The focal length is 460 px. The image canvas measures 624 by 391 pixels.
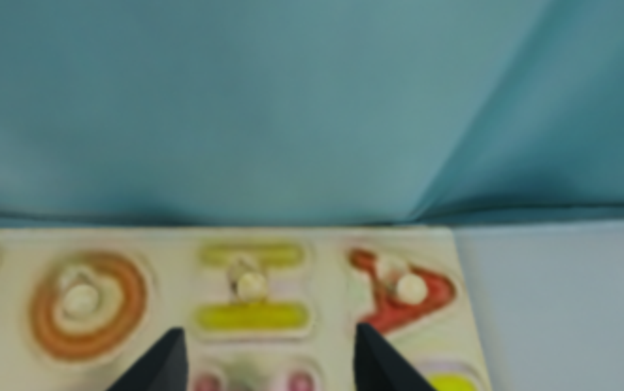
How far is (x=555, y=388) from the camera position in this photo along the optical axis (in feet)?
0.529

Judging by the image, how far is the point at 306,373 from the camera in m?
0.150

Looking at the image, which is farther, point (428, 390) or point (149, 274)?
point (149, 274)

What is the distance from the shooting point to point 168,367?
8.9 cm

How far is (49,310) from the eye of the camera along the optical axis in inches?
6.02

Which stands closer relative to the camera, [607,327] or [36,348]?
[36,348]

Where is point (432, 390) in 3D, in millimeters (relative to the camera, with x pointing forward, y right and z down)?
(76, 20, 32)

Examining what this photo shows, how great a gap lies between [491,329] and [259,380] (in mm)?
85

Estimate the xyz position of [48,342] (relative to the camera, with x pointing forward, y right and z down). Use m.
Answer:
(0.148, -0.085, 0.047)

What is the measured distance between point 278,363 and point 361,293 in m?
0.037

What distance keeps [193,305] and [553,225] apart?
0.147 m

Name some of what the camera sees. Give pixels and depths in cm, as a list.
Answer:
- letter (393,288): 16.5 cm

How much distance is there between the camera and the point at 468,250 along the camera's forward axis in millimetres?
182

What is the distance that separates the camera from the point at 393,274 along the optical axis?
168 millimetres

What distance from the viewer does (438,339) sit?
6.27 inches

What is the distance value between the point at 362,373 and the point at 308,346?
5.9cm

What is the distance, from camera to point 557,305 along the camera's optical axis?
17.5cm

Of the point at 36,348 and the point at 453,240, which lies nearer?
the point at 36,348
